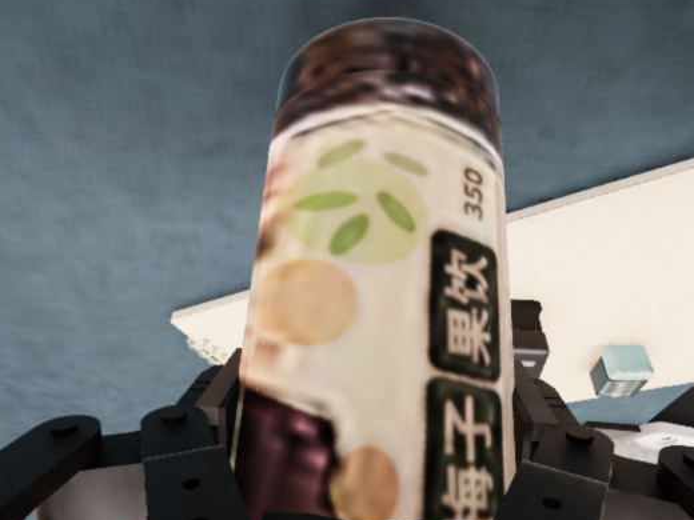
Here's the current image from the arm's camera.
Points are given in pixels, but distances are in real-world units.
Q1. What's the spatial distance between the spot at pixel (485, 318) and the spot at pixel (311, 500)?
A1. 0.051 m

Q2. Given the spot at pixel (485, 318) and the spot at pixel (112, 175), return the one farther from the camera.
A2. the spot at pixel (112, 175)

Q3. How far back from the lens is the spot at pixel (606, 80)?
A3. 0.216 m

Q4. What's the range from the camera to the spot at pixel (311, 500)?
A4. 0.100 m

Q5. What depth would a depth sensor at the camera report for the spot at pixel (434, 171)?
A5. 0.126 m

Q6. Is the spot at pixel (393, 232) nearer the camera than the spot at pixel (659, 275), or is it the reverse?
A6. the spot at pixel (393, 232)

Q7. If you measured straight from the spot at pixel (434, 171) to the spot at pixel (393, 232) with a ruler, what would you get?
A7. 0.019 m

